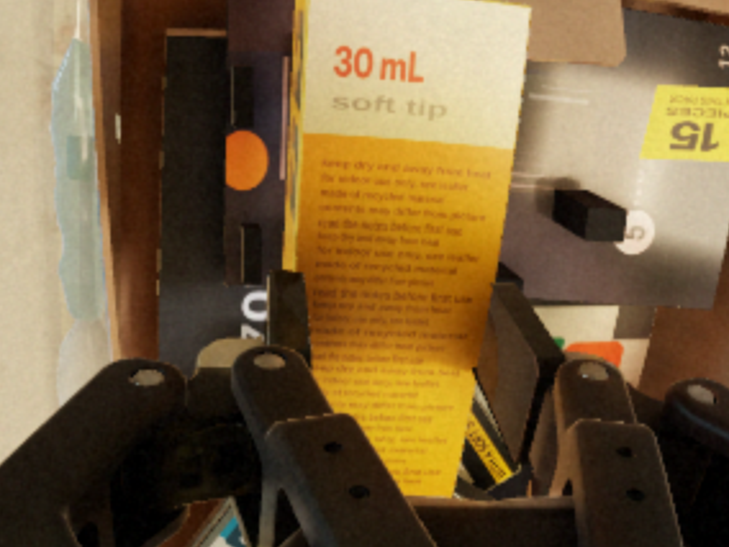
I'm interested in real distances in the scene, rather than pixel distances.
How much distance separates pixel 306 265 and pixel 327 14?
5.0 cm

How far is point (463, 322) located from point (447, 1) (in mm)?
67

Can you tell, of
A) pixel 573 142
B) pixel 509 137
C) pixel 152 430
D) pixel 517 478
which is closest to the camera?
pixel 152 430

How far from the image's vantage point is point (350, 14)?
14.4cm

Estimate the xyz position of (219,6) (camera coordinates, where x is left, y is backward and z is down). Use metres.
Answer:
(0.057, -0.317, -0.110)

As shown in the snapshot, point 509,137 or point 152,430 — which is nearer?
point 152,430

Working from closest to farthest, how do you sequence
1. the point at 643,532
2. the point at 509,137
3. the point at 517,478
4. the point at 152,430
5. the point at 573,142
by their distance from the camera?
the point at 643,532 < the point at 152,430 < the point at 509,137 < the point at 573,142 < the point at 517,478

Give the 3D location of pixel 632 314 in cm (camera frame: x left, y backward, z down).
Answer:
(-13.2, -38.4, 1.8)

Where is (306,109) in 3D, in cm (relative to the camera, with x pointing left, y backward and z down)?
(1.0, -15.0, -3.1)

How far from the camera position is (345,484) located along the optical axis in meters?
0.09

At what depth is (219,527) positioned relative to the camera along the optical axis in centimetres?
29.9

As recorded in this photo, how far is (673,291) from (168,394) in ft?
0.86

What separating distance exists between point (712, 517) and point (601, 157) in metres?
0.19

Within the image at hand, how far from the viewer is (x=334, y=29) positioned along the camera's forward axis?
0.475 feet

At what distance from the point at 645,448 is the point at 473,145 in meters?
0.07

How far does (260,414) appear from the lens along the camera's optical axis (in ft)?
0.36

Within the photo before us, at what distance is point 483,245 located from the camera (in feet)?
0.54

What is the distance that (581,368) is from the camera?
130 millimetres

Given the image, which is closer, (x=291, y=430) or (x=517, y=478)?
(x=291, y=430)

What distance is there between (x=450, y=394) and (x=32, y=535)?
113 mm

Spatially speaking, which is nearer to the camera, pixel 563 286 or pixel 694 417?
pixel 694 417

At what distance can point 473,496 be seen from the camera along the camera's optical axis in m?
0.30

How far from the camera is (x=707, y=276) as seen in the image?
0.32 m
